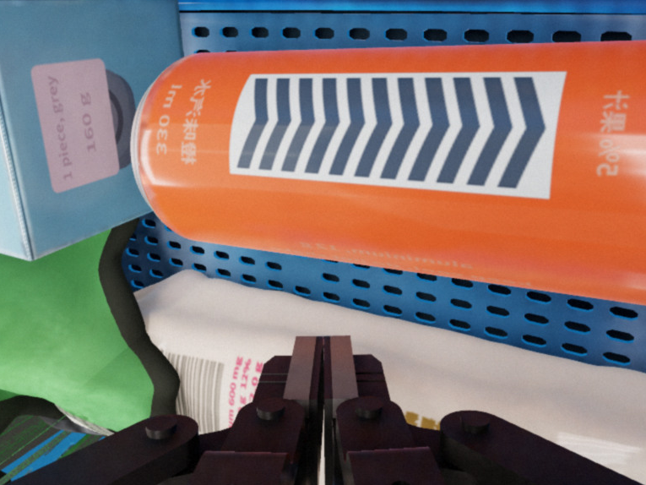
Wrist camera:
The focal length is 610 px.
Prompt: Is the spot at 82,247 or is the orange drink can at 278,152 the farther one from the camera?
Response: the spot at 82,247

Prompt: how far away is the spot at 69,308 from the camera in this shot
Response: approx. 21.7cm

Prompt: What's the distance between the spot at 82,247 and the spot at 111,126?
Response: approx. 6.5cm

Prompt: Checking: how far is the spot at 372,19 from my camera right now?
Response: approx. 17.9cm

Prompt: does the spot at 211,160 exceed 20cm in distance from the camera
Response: no

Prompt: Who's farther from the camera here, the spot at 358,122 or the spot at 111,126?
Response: the spot at 111,126

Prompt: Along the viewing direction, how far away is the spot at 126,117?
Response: approx. 19.9cm

